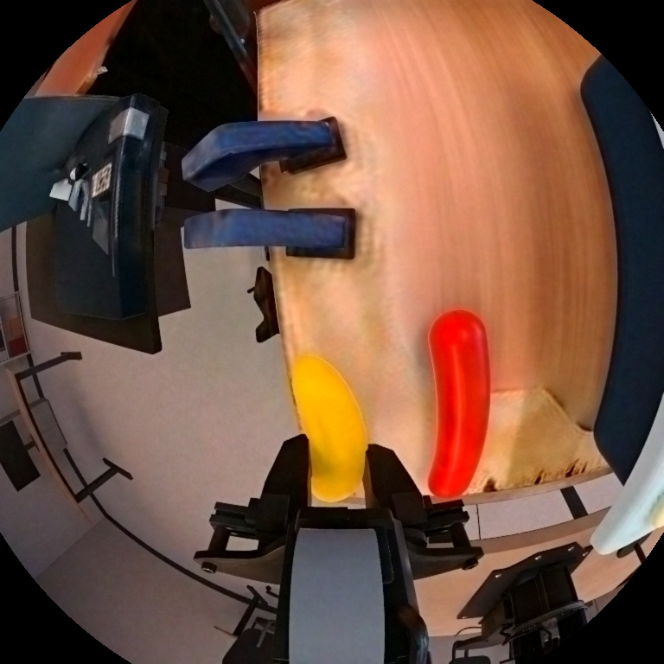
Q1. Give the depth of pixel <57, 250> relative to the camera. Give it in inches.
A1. 11.5 in

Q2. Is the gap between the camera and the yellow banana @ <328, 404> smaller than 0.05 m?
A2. no

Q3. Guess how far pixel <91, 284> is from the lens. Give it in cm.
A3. 26.8 cm

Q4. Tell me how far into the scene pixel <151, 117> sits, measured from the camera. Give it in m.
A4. 0.216 m

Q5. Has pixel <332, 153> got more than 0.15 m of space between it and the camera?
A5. no

